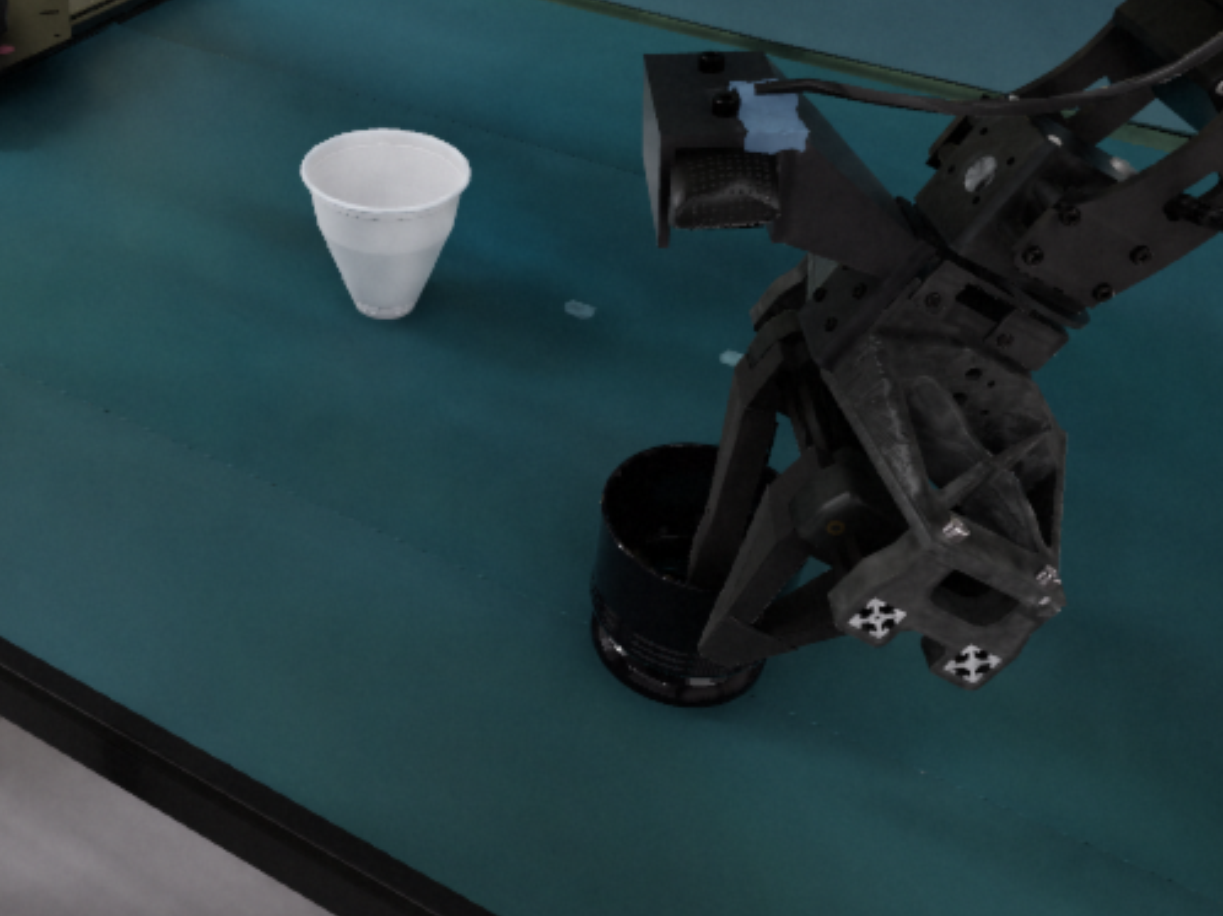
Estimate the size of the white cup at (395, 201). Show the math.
Actual span ≈ 8.2 cm
Opposite edges: (370, 130), (424, 283)
Apparent span = √((424 - 370)² + (283 - 130)²) = 162 px
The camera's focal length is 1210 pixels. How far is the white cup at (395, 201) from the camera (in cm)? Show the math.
Depth = focal length × actual span / apparent span = 1210 × 8.2 / 162 = 61.2 cm
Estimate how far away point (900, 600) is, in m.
0.295
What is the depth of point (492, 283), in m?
0.647
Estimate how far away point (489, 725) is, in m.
0.428
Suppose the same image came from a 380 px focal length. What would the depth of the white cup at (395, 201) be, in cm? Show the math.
Depth = focal length × actual span / apparent span = 380 × 8.2 / 162 = 19.2 cm
